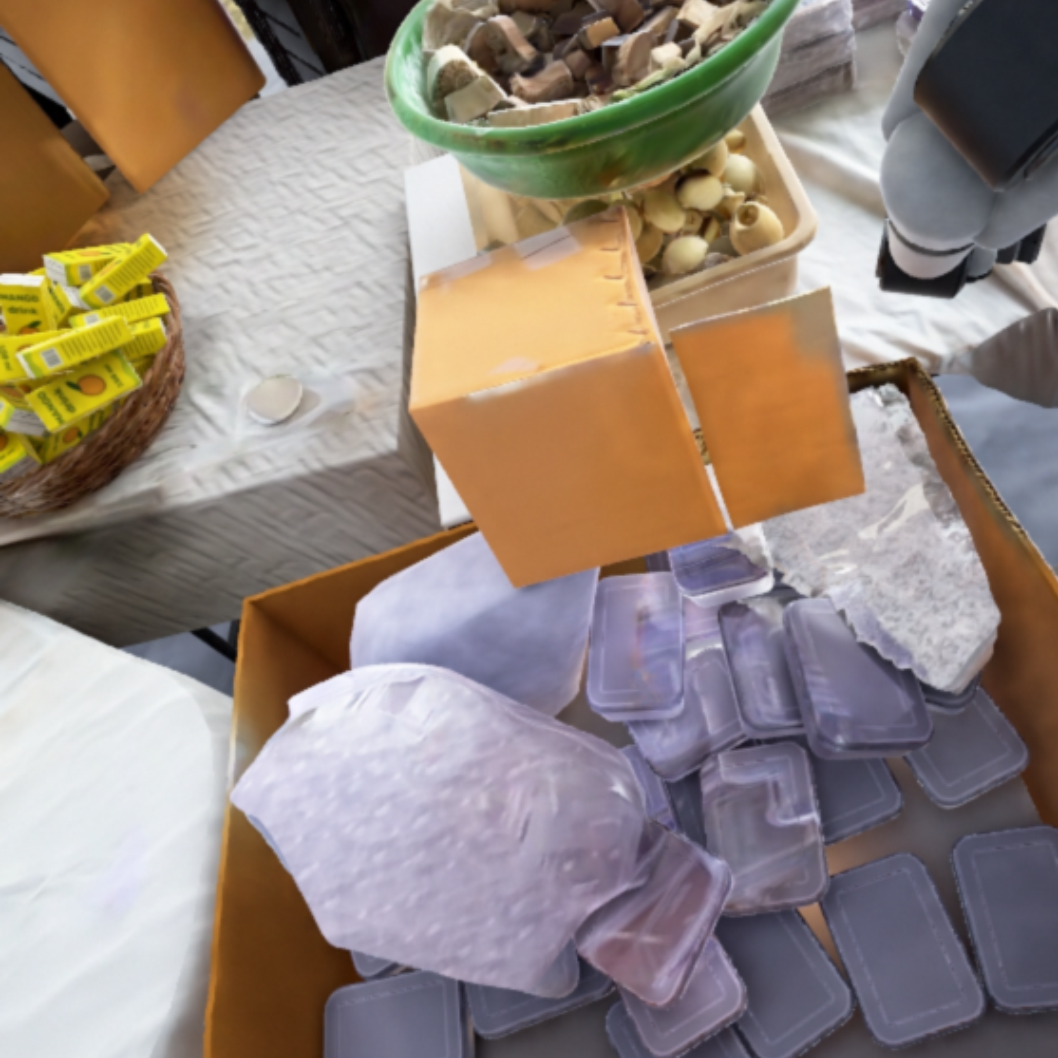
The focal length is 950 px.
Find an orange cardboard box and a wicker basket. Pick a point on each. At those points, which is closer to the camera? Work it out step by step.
Orange cardboard box: at (606, 420), depth: about 68.3 cm
Wicker basket: at (56, 489), depth: about 114.9 cm
Depths: 68.3 < 114.9
Closer to the camera: orange cardboard box
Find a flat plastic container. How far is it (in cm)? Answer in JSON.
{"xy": [1017, 960], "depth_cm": 73.7}
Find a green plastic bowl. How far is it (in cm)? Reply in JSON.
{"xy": [620, 133], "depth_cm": 81.7}
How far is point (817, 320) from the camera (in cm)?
58.0
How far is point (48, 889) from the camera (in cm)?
93.9
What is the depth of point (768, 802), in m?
0.810
